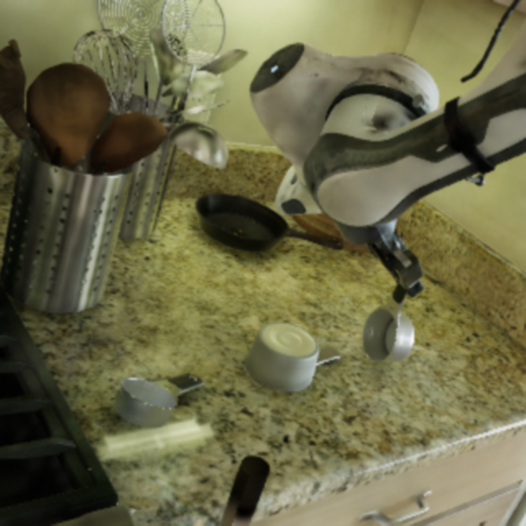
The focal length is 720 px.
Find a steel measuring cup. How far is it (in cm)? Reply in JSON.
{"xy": [383, 321], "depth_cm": 99.1}
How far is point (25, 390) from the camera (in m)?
0.691
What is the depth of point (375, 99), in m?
0.648
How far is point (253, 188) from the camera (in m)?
1.322
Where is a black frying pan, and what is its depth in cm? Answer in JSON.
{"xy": [247, 214], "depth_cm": 124.9}
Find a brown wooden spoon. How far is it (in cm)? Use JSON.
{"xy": [79, 112], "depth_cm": 80.6}
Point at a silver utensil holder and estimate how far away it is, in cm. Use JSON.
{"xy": [69, 273], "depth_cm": 81.0}
